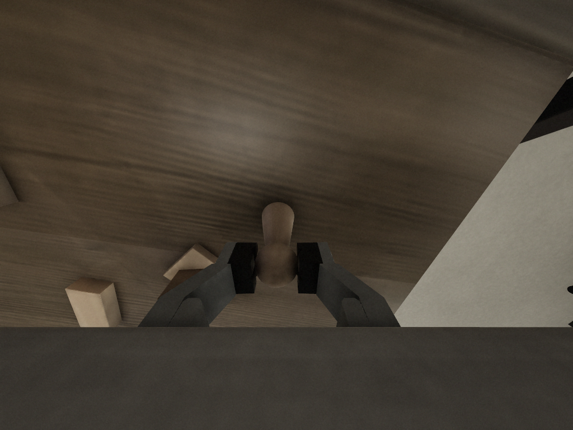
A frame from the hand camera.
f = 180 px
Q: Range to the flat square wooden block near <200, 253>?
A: 147 mm
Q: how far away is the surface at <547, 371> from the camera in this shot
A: 32 mm
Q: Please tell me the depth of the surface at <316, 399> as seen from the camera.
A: 29 mm
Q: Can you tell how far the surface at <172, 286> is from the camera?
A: 137 mm
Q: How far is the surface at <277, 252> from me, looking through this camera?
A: 77 mm
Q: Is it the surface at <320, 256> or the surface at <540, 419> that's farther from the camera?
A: the surface at <320, 256>
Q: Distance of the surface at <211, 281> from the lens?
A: 64 mm
